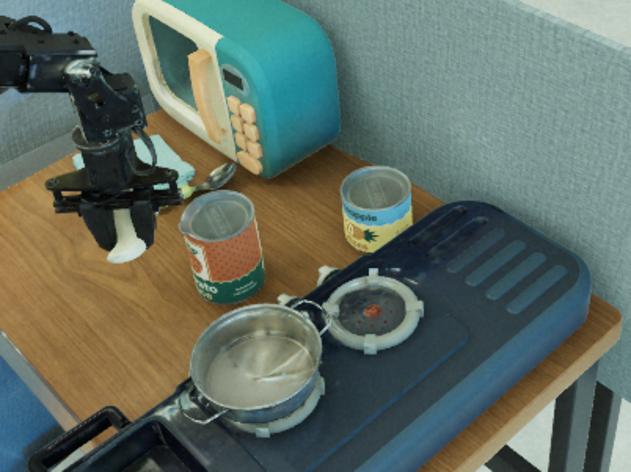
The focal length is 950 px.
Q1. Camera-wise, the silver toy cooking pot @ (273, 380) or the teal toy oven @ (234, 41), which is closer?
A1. The nearer one is the silver toy cooking pot.

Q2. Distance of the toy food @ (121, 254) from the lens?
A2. Approximately 76cm.

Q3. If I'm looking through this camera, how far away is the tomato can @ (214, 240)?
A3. Maybe 83cm.

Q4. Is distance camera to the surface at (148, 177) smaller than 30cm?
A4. no

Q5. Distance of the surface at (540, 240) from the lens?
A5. About 84cm.

